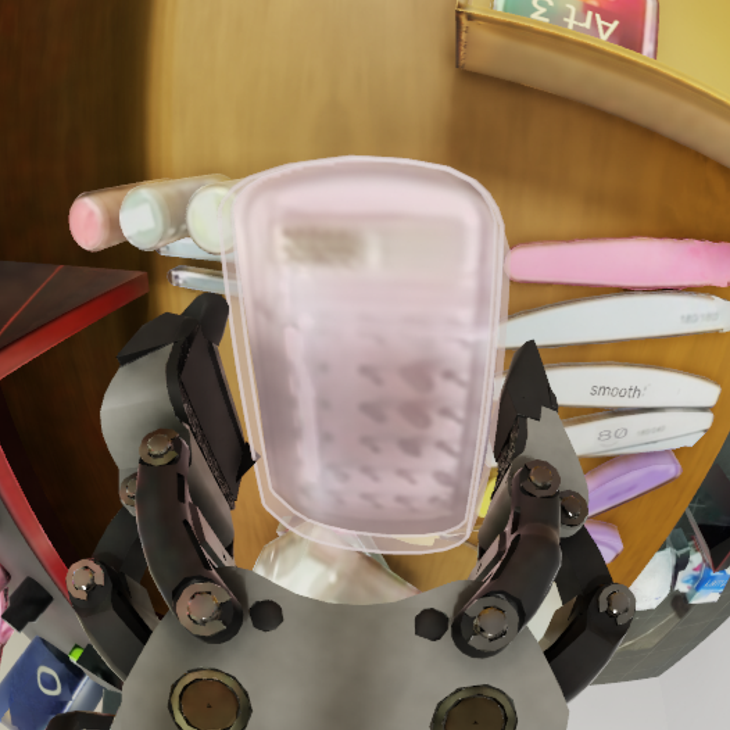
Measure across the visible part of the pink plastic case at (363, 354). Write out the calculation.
Actual size ≈ 6.8 cm
Endpoints: (234, 354), (505, 354)
Size in the image = 505 - 234 = 271 px
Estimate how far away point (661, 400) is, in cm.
23.5
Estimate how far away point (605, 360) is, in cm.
24.0
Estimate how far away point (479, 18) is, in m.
0.109
